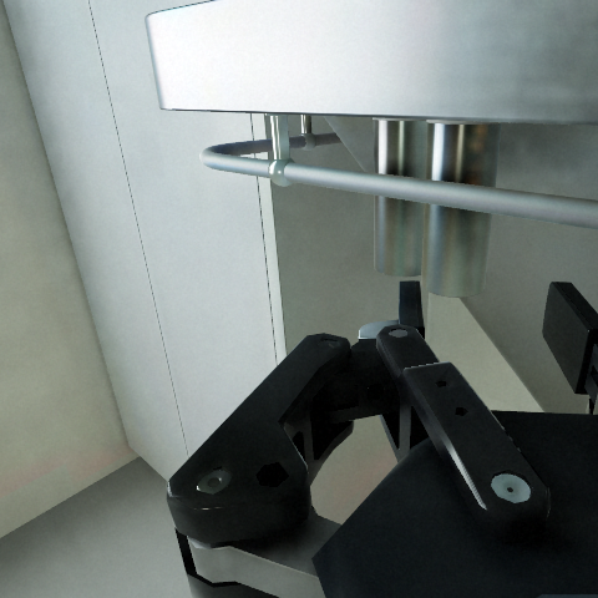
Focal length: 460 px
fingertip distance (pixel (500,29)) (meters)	0.089
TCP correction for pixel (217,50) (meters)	0.120 to the left, 0.088 up
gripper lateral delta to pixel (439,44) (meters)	0.018 to the left
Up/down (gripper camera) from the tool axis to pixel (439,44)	up
